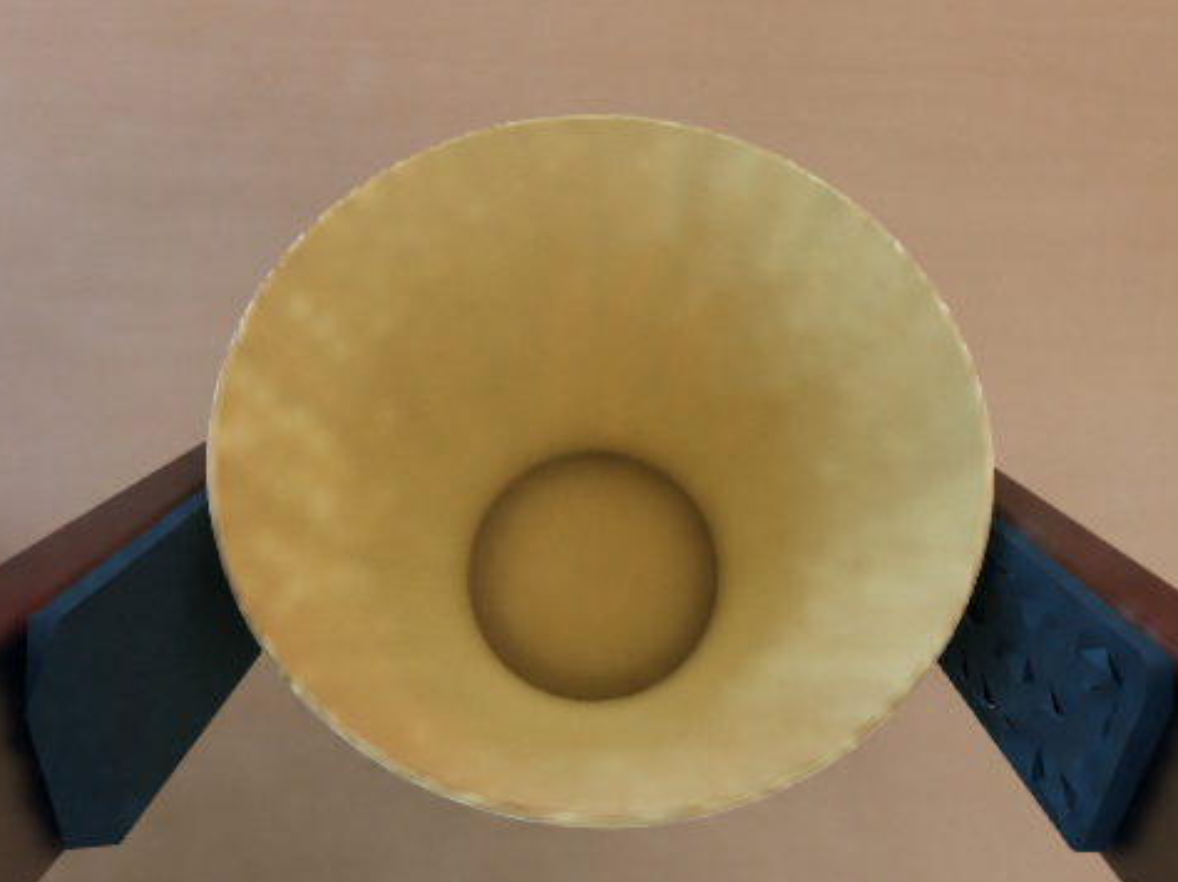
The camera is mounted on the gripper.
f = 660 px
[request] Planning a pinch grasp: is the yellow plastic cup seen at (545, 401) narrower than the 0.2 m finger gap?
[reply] yep
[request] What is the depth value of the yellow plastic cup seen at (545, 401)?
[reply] roughly 12.9 cm
